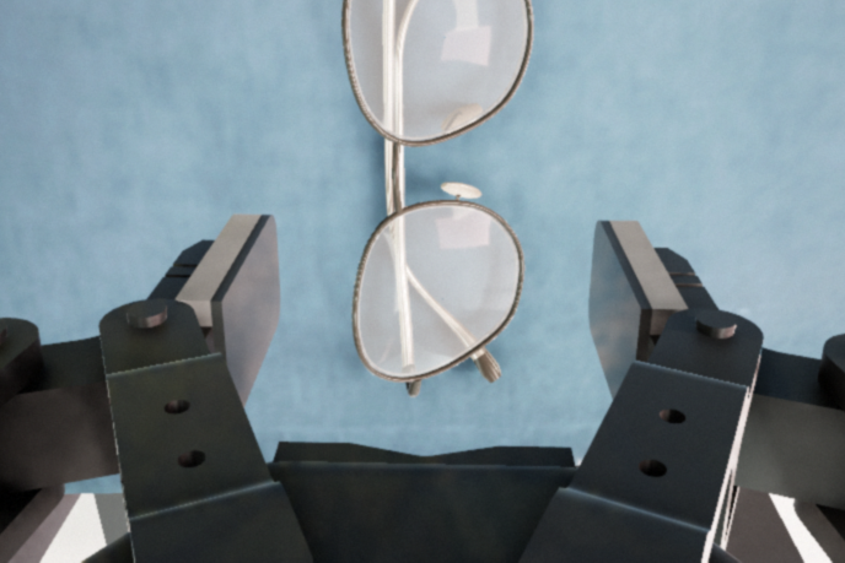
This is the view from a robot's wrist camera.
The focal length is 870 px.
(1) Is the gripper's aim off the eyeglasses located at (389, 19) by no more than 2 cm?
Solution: No.
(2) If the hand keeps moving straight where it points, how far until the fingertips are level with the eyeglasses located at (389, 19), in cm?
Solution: 6.3
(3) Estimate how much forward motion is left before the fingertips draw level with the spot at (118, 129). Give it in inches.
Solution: 3.4
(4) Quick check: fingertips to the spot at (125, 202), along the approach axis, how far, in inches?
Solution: 3.4
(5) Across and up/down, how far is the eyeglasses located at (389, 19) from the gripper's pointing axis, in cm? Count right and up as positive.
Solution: [-1.2, 3.6]
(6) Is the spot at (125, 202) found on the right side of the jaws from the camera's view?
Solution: No.
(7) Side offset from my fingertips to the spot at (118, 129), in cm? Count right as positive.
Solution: -8.8
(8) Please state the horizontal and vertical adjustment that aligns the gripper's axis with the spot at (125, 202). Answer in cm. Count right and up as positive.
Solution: [-8.8, -1.9]
